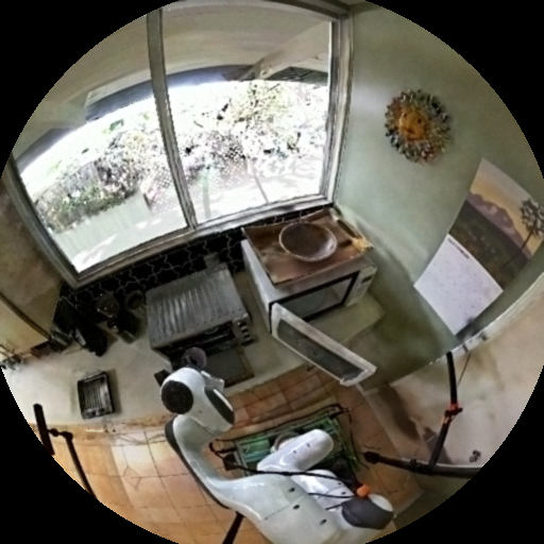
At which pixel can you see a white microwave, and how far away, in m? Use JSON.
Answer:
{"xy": [285, 305], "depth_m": 0.971}

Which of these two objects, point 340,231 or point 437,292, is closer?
point 437,292

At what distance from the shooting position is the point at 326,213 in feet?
3.339

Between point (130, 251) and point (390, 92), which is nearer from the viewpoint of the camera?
point (390, 92)

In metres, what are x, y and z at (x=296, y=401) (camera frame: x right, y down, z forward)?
(0.217, 1.122, 1.460)

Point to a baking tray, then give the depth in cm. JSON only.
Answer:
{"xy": [88, 398], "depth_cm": 60.2}

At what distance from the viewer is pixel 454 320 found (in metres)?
0.546

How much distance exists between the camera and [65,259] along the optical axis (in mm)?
620

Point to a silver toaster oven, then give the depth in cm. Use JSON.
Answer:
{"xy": [183, 300], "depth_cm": 77.2}

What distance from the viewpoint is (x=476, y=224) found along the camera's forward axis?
38.5 centimetres

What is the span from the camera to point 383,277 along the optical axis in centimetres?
94.2

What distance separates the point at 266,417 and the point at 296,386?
392 millimetres

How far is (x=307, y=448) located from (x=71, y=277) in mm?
1319

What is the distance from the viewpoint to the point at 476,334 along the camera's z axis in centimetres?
45.1

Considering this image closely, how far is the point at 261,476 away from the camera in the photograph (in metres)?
0.202

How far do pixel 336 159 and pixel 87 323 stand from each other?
1.656 meters

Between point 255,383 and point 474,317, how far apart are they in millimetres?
956

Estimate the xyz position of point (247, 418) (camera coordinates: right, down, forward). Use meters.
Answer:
(-0.213, 1.246, 1.361)

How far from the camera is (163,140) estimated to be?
569mm

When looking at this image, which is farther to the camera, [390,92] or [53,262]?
[53,262]
